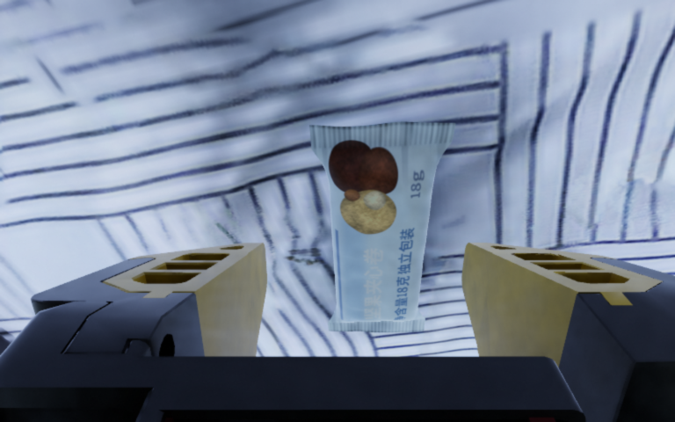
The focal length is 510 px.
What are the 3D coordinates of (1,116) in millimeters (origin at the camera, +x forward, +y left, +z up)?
(153, 101, 28)

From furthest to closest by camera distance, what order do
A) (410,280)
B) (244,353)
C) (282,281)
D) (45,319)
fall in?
(282,281)
(410,280)
(244,353)
(45,319)

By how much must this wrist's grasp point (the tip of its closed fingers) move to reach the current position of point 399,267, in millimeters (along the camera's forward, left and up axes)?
(34, -14, -5)

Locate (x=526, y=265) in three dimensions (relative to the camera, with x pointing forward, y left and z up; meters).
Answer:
(0.106, -0.039, -0.011)

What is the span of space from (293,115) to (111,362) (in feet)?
0.327

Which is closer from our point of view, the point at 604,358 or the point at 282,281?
the point at 604,358

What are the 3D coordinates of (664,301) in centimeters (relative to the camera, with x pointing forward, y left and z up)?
(8.0, -5.1, -1.4)

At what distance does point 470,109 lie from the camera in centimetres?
14.5

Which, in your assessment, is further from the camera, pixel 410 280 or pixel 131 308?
pixel 410 280

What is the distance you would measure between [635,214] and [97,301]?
16.7cm

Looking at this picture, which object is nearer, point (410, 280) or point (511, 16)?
point (511, 16)

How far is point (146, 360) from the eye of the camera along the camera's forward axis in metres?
0.061

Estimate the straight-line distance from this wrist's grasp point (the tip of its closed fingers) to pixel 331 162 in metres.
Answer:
0.032

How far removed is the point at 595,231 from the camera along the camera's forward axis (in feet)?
0.581

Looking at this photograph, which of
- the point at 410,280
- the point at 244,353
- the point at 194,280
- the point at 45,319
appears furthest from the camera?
the point at 410,280

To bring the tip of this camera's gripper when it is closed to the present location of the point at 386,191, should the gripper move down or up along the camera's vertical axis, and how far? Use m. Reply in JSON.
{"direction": "up", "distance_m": 0.021}

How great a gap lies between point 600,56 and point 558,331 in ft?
0.269

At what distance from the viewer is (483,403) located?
0.180 ft

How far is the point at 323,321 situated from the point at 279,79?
4.75 inches

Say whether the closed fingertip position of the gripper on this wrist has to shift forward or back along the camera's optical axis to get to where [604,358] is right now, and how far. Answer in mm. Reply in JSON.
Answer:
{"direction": "back", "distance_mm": 71}

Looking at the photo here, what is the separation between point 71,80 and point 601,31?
143 mm

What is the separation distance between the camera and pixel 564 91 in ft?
0.461

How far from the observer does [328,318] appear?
22.4 centimetres

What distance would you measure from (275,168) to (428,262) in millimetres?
72

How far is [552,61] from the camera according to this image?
0.135 meters

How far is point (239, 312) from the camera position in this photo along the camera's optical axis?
0.374 feet

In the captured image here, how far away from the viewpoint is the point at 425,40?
13.2 cm
